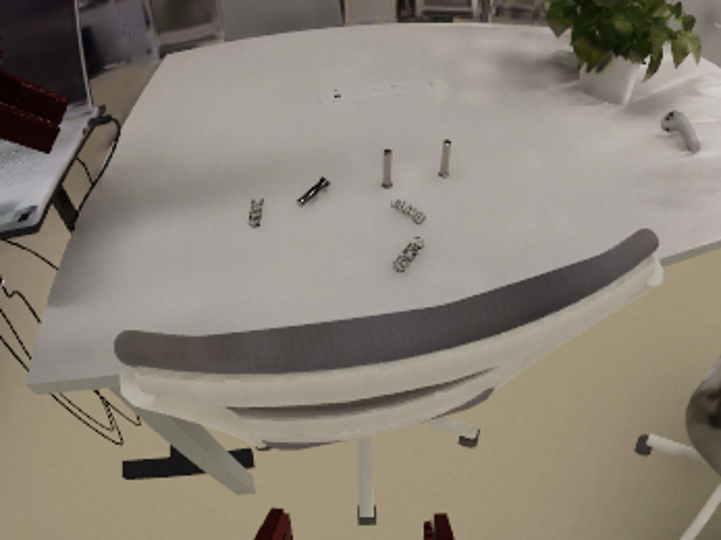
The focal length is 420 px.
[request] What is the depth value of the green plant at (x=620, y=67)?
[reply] It's about 0.762 m away.
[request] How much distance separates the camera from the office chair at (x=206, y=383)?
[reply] Depth: 0.231 m.
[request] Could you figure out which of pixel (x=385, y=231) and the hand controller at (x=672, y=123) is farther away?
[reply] It's the hand controller at (x=672, y=123).
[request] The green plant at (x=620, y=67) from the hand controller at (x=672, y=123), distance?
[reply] It's about 0.184 m.
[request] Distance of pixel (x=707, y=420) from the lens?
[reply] Close to 0.559 m.
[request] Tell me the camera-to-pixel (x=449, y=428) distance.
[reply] That's 0.989 m.
